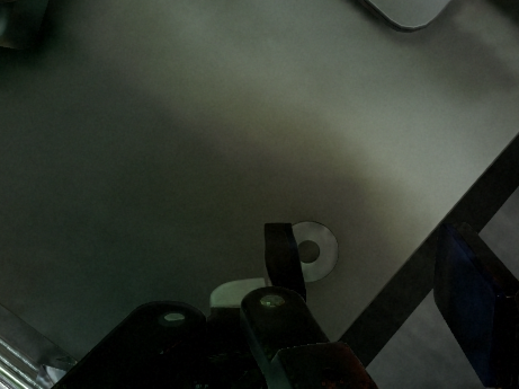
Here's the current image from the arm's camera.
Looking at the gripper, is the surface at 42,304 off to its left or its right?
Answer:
left
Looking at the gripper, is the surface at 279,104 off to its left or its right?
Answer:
left
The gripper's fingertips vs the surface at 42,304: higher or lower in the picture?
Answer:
higher
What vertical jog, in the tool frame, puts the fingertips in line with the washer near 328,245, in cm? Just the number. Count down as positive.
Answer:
1.4
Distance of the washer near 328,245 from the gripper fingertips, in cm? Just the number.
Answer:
4.0
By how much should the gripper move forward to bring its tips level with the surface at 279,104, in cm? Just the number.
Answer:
4.9
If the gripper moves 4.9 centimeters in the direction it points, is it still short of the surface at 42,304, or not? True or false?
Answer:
false
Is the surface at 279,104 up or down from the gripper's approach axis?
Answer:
up
